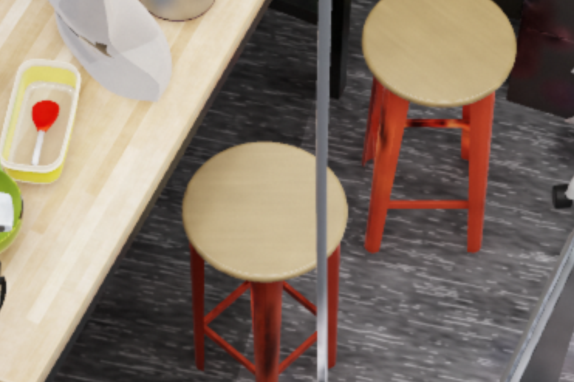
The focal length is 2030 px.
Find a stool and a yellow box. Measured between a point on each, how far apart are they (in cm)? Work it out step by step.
Stool: at (265, 246), depth ≈ 409.4 cm
Yellow box: at (42, 73), depth ≈ 382.2 cm
Gap across the image ≈ 50.0 cm
Depth gap = 409.4 - 382.2 = 27.2 cm
Distance = √(gap across the image² + depth gap²) = √(50.0² + 27.2²) = 56.9 cm
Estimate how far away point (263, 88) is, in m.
5.09
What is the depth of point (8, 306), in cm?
360.8
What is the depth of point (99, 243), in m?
3.69
